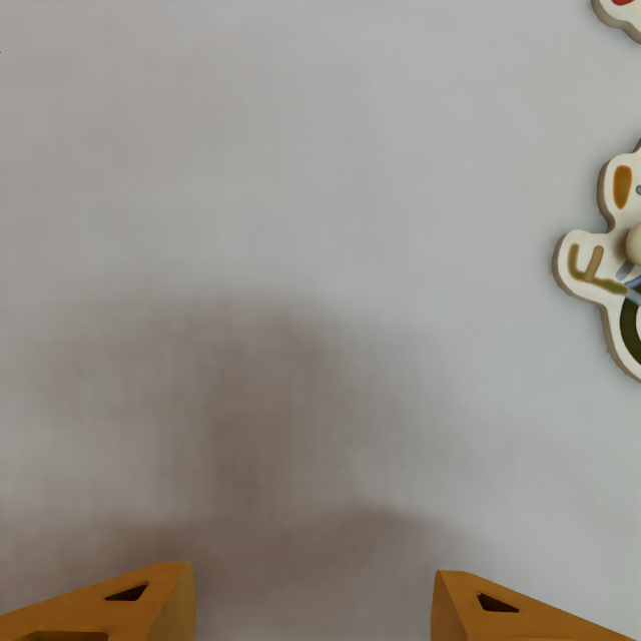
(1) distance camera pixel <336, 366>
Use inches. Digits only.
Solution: 5.3
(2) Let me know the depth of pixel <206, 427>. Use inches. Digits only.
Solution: 5.3
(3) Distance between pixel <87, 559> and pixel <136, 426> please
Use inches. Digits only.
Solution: 1.3
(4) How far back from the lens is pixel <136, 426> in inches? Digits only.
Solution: 5.3
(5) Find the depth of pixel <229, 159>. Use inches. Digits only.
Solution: 5.4
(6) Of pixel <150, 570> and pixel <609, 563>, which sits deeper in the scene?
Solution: pixel <609, 563>
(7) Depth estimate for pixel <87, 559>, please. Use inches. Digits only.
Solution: 5.2
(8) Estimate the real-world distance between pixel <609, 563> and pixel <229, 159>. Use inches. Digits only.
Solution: 5.3
